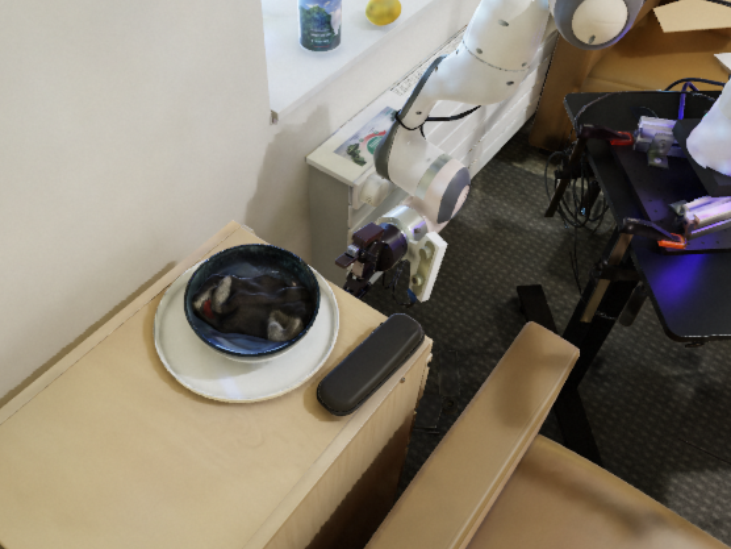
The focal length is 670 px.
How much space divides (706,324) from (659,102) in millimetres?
560

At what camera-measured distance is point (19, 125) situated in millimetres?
812

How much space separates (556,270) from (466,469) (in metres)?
1.274

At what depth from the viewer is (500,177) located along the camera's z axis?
230.4cm

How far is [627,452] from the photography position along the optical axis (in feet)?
5.495

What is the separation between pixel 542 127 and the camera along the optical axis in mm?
2141

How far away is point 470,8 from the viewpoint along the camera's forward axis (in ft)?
5.646

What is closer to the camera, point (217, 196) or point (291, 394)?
point (291, 394)

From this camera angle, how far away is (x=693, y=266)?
108.5cm

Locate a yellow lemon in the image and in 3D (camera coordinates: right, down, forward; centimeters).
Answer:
(385, 12), at (4.2, -53.9, 137.5)

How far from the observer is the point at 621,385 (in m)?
1.798

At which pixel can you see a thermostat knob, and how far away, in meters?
(376, 194), 1.373 meters

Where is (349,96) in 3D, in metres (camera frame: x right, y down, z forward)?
(-0.036, -0.382, 1.434)

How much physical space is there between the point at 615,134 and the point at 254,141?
67.0cm

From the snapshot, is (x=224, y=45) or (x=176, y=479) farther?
(x=224, y=45)

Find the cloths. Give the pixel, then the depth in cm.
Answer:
(264,310), 93.9 cm

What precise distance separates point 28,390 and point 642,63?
1859 millimetres

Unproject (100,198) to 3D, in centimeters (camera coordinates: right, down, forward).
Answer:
(-39.3, -11.3, 98.1)

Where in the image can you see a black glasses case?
(385, 340)

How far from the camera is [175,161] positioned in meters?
1.078

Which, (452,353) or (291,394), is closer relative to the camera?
(291,394)
